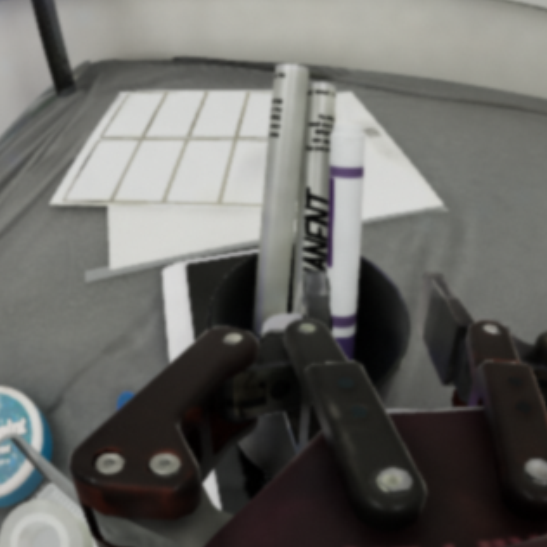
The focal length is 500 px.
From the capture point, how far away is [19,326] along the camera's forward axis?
1.131ft

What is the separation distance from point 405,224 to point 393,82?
0.274 metres

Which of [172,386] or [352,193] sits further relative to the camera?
[352,193]

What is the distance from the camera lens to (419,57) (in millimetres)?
584

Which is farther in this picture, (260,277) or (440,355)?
(260,277)

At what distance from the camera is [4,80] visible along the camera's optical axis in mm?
697

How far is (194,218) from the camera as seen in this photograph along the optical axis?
41.5cm

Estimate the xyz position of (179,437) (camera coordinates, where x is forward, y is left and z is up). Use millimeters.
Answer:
(86, 17, -30)

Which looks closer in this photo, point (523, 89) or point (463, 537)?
point (463, 537)

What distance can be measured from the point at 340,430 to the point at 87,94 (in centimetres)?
61.7

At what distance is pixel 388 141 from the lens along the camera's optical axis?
0.492 meters

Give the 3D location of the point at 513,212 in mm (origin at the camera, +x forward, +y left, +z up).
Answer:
(422, -223, 58)

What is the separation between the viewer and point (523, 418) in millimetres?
83

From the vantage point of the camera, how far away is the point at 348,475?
0.074 meters

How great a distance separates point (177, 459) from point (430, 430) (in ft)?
0.158

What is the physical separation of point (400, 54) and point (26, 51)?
1.828 ft

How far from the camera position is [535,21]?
0.508m

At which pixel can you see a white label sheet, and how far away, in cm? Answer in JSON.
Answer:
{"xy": [179, 130], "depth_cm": 50.6}
